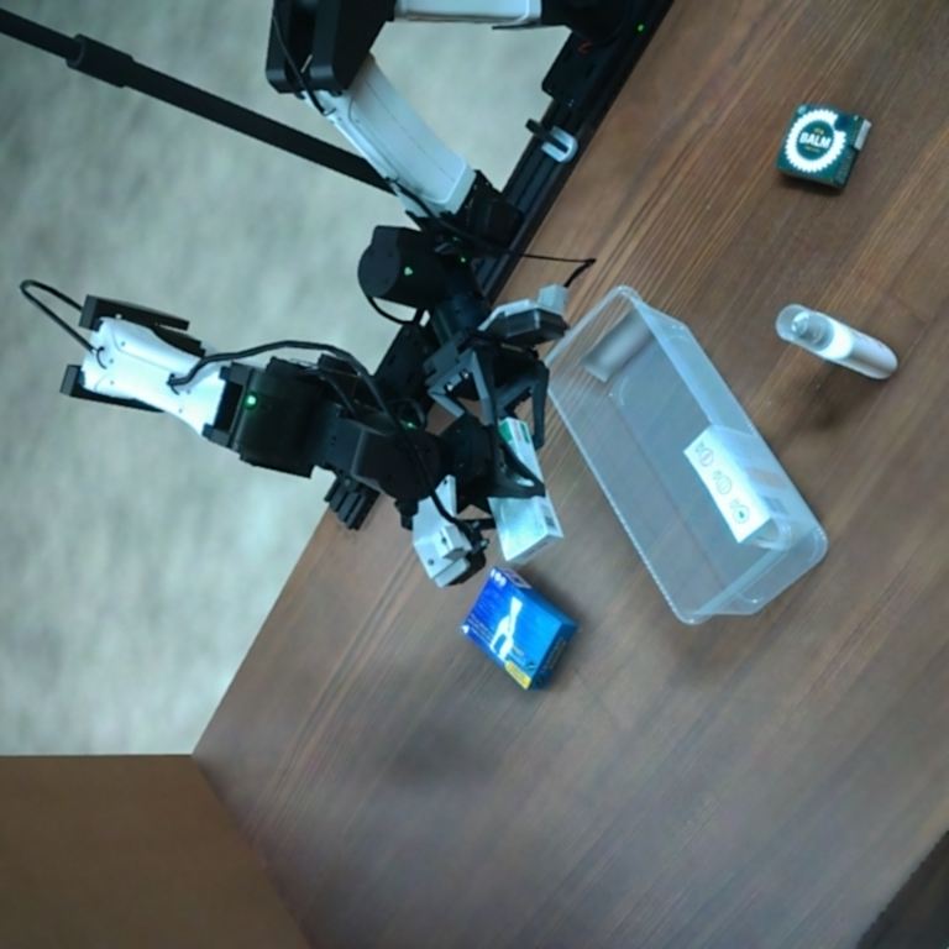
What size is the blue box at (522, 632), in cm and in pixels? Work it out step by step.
Actual span ≈ 11.3 cm
Opposite edges: (479, 595), (557, 662)
Span in the image = √((557 − 479)² + (662 − 595)²) = 103 px
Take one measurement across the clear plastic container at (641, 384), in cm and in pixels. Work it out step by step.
Actual span ≈ 32.3 cm
Opposite edges: (582, 321), (769, 601)
Span in the image = √((769 − 582)² + (601 − 321)²) = 337 px
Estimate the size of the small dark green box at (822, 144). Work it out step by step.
Actual span ≈ 6.5 cm
Opposite edges: (809, 179), (836, 111)
Span in the image = √((836 − 809)² + (179 − 111)²) = 73 px
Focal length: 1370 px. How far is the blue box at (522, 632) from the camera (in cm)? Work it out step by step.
Distance from the camera = focal length × actual span / span in the image = 1370 × 11.3 / 103 = 150.3 cm
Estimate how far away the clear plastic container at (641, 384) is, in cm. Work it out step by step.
Distance from the camera = focal length × actual span / span in the image = 1370 × 32.3 / 337 = 131.3 cm
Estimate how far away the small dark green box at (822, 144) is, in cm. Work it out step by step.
Distance from the camera = focal length × actual span / span in the image = 1370 × 6.5 / 73 = 122.0 cm
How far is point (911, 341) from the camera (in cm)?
119.9
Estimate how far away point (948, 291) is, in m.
1.18
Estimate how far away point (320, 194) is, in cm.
296.1
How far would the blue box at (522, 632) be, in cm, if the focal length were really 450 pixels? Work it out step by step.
Distance from the camera = focal length × actual span / span in the image = 450 × 11.3 / 103 = 49.4 cm
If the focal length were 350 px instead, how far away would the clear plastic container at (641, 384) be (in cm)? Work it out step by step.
Distance from the camera = focal length × actual span / span in the image = 350 × 32.3 / 337 = 33.5 cm
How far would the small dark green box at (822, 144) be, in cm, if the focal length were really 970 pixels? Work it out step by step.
Distance from the camera = focal length × actual span / span in the image = 970 × 6.5 / 73 = 86.4 cm
